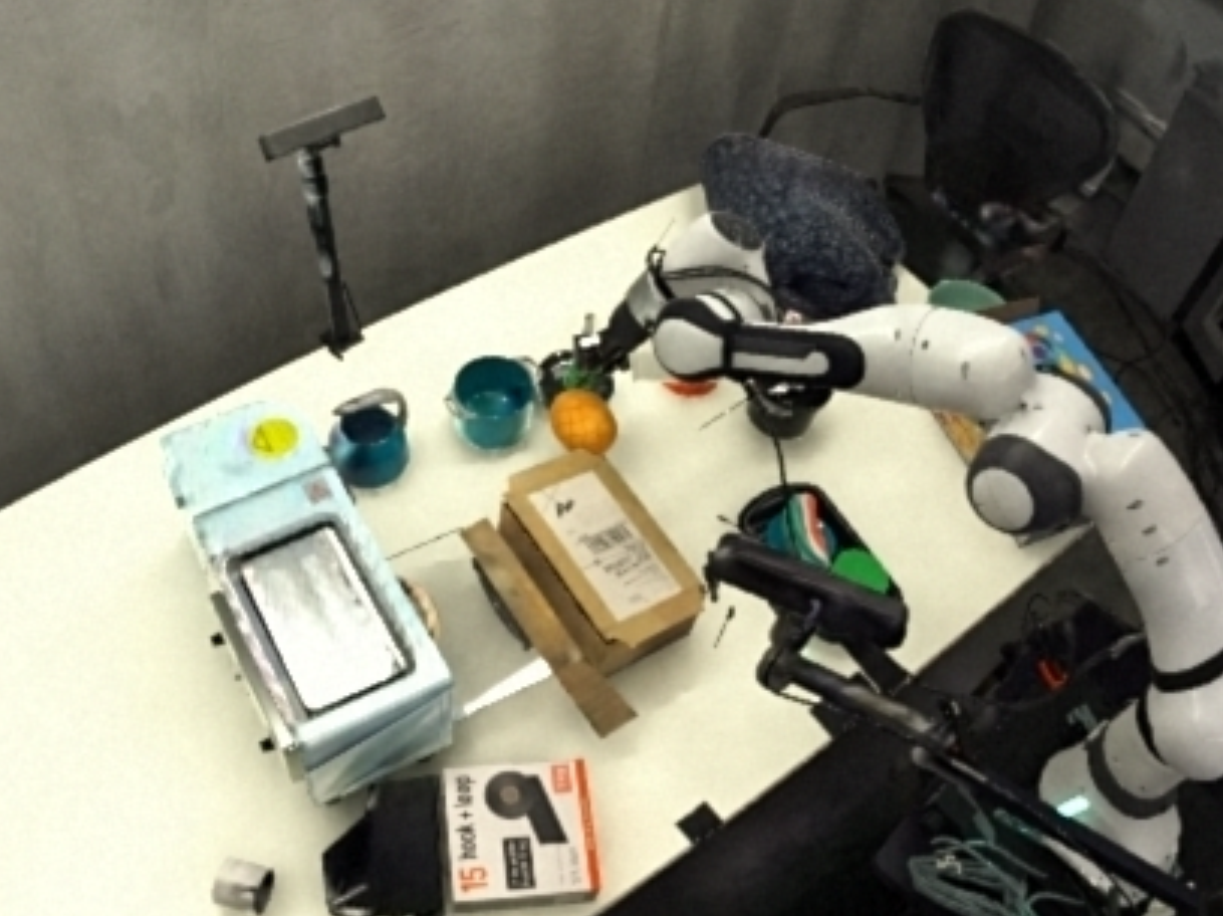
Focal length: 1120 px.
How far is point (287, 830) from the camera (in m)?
1.278
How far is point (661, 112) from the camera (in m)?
2.107
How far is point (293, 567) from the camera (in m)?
1.231
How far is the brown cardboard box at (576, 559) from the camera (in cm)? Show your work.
Physical size ≈ 28.5 cm
Opposite edges: (513, 473), (648, 656)
Size in the image = √((648 − 513)² + (656 − 473)²) = 227 px
Depth = focal length × physical size ÷ size in the image = 1120 × 28.5 ÷ 227 = 140.6 cm
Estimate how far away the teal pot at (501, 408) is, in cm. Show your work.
Physical size ≈ 13.9 cm
Opposite edges: (477, 448), (500, 356)
Size in the image = √((500 − 477)² + (448 − 356)²) = 95 px
Depth = focal length × physical size ÷ size in the image = 1120 × 13.9 ÷ 95 = 163.9 cm
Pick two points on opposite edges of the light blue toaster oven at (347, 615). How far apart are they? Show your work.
Physical size ≈ 48.1 cm
Opposite edges: (222, 413), (433, 754)
Size in the image = √((433 − 222)² + (754 − 413)²) = 401 px
